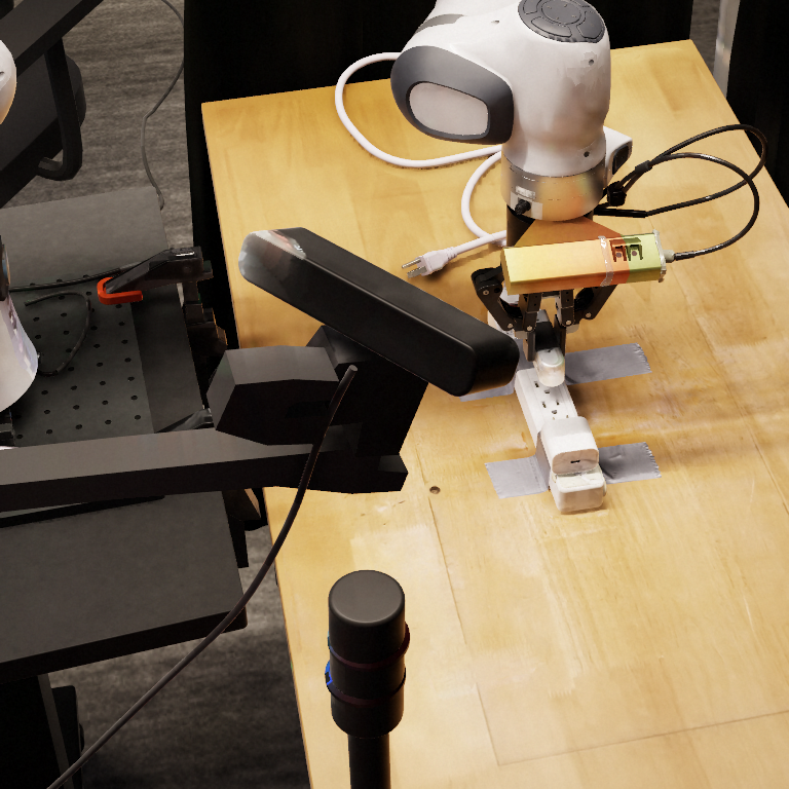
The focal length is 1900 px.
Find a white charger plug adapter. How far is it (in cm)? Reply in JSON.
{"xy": [574, 448], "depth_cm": 165.0}
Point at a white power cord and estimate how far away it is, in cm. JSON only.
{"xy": [433, 262], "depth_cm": 190.4}
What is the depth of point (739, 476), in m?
1.702
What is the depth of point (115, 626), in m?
1.496
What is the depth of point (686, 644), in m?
1.559
